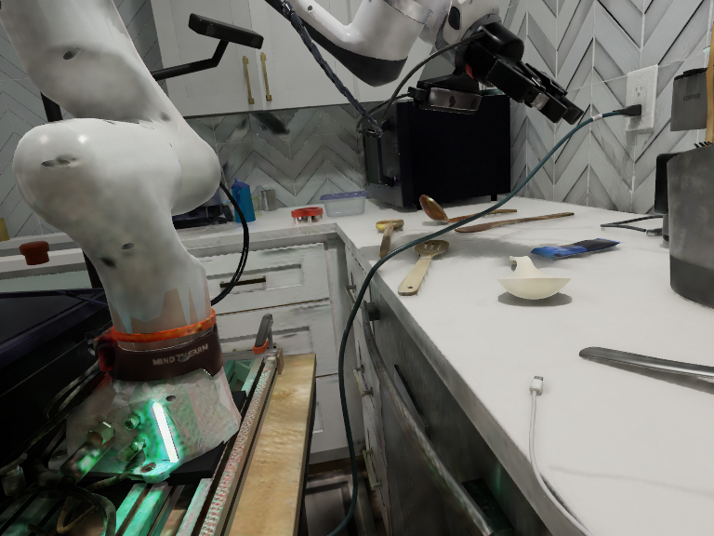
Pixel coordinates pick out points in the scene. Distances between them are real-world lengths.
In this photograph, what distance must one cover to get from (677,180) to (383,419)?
690 mm

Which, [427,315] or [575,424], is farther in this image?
[427,315]

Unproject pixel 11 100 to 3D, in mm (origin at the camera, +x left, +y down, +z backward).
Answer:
(1322, -642, -1634)

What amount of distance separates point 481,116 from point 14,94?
68.09 inches

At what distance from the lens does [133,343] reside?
47.9cm

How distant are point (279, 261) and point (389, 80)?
76.1cm

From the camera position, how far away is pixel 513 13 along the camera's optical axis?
4.389 ft

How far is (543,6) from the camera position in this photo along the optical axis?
3.893 ft

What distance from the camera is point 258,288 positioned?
132.5 cm

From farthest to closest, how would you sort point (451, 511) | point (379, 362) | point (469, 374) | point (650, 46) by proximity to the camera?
point (650, 46), point (379, 362), point (451, 511), point (469, 374)

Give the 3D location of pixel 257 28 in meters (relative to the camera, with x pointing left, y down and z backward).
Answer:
(0.329, -0.795, -1.417)

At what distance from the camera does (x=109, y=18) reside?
445mm

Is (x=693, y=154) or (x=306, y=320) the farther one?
(x=306, y=320)

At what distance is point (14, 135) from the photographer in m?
1.66

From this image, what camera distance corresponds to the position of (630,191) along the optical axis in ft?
3.17

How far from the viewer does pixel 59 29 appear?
41.3 cm

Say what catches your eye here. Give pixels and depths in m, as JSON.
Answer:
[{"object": "blue packet", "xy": [557, 250], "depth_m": 0.653}, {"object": "red ring", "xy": [310, 213], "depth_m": 1.318}, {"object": "clear container", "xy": [332, 207], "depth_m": 1.389}, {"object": "slotted wooden spoon", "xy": [410, 280], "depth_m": 0.594}, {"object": "cream serving spoon", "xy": [520, 283], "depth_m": 0.476}]

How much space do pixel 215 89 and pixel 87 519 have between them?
4.339 feet
